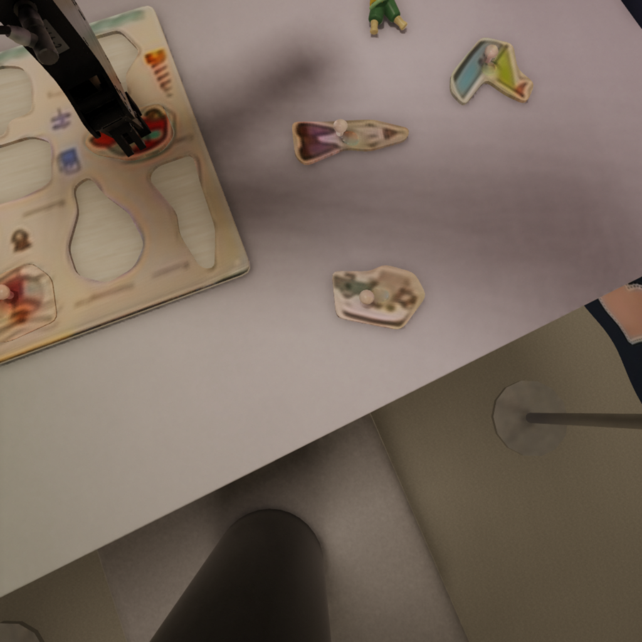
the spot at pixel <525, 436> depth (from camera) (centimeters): 103.9
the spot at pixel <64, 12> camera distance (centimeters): 23.6
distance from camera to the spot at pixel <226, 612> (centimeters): 37.5
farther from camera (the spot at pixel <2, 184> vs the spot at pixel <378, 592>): spot at pixel <378, 592>
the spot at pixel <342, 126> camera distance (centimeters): 34.4
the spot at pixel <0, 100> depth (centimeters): 35.5
